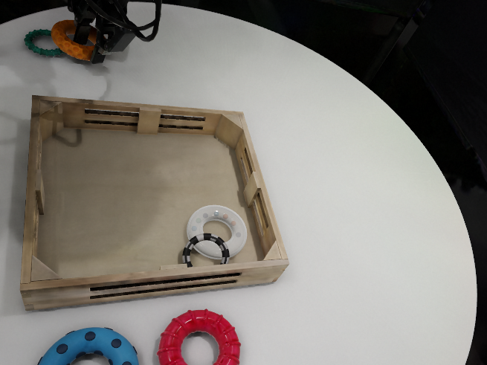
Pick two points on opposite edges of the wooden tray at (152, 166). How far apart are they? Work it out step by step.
Actual size ≈ 30.3 cm
Edge pixels: (25, 202), (275, 218)
Size in the image = √((275 − 25)² + (218 − 202)²) = 251 px
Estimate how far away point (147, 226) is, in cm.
56.4
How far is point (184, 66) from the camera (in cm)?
79.4
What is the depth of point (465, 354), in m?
0.627
